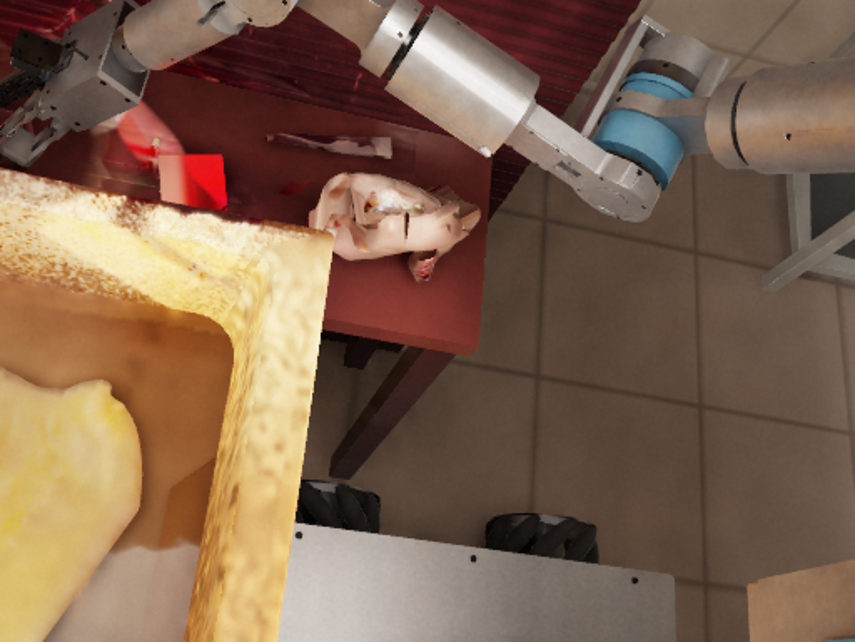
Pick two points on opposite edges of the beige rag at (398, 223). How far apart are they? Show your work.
Physical size ≈ 14.0 cm
Edge pixels: (320, 198), (458, 242)
Size in the image = √((458 − 320)² + (242 − 198)²) = 145 px
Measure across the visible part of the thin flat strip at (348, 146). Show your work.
Physical size ≈ 11.2 cm
Edge pixels: (284, 143), (390, 148)
Size in the image = √((390 − 284)² + (148 − 143)²) = 106 px
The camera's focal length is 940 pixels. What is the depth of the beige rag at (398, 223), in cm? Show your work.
Depth = focal length × physical size / size in the image = 940 × 14.0 / 145 = 90.8 cm
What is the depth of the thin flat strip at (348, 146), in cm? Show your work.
Depth = focal length × physical size / size in the image = 940 × 11.2 / 106 = 99.3 cm
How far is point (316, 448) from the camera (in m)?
1.556
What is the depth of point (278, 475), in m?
0.670
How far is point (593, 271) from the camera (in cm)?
182.8
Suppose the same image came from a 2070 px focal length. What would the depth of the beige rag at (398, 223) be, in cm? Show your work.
Depth = focal length × physical size / size in the image = 2070 × 14.0 / 145 = 199.9 cm
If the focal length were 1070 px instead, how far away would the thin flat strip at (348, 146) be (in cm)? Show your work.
Depth = focal length × physical size / size in the image = 1070 × 11.2 / 106 = 113.1 cm
